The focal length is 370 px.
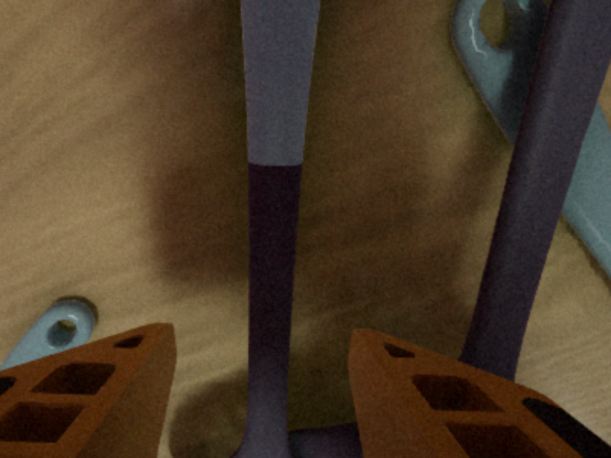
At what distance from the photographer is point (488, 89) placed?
11.0 centimetres

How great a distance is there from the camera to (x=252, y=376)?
0.411ft

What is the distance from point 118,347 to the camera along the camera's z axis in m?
0.077

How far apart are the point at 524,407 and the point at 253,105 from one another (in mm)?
82

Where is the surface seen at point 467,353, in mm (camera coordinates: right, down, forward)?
(42, 34, 116)

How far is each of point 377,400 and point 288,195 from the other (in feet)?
0.174

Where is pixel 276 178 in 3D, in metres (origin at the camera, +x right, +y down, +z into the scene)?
(-0.011, -0.015, 0.101)

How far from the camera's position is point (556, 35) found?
90mm

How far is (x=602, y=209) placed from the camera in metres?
0.128

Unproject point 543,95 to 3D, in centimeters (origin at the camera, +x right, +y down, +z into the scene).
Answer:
(5.2, -3.2, 9.4)

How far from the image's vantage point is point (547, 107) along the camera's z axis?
9.4 cm

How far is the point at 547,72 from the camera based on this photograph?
9.2 cm

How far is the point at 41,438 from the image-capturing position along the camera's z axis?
59 mm

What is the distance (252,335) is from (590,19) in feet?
0.382

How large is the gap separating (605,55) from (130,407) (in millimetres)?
122

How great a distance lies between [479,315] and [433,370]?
41 millimetres

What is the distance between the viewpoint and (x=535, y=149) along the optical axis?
0.319ft

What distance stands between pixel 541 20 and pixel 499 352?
0.088m
